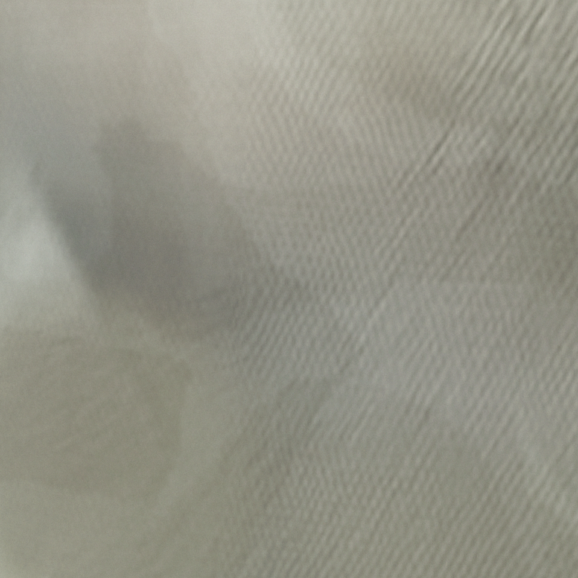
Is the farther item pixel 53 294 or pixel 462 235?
pixel 53 294

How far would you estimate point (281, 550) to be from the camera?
0.713 ft

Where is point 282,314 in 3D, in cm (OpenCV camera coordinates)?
(-0.2, 0.8, 20.8)

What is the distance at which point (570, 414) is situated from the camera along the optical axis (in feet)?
0.648

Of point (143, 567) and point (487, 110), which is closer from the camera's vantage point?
point (487, 110)

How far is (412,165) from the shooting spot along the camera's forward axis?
194mm

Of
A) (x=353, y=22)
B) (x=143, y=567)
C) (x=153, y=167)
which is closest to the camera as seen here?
(x=353, y=22)

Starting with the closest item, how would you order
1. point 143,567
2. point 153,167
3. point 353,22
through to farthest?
point 353,22
point 153,167
point 143,567

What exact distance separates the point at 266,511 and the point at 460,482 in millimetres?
63

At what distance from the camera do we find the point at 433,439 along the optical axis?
20.4cm

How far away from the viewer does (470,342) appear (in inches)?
7.86

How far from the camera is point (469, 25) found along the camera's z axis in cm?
18.0

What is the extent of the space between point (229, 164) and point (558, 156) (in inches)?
3.76

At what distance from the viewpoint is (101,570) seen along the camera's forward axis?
0.234 metres

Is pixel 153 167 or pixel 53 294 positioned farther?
pixel 53 294

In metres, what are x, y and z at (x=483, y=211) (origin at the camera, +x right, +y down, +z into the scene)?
(0.057, -0.023, 0.194)

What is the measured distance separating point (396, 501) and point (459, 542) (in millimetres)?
23

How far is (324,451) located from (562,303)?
3.36 inches

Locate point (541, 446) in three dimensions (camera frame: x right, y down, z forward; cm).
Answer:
(7.6, 4.7, 19.9)

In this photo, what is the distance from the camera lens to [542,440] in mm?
199

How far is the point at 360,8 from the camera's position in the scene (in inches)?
7.21

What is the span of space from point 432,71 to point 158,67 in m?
0.081

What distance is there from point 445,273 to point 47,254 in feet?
0.437
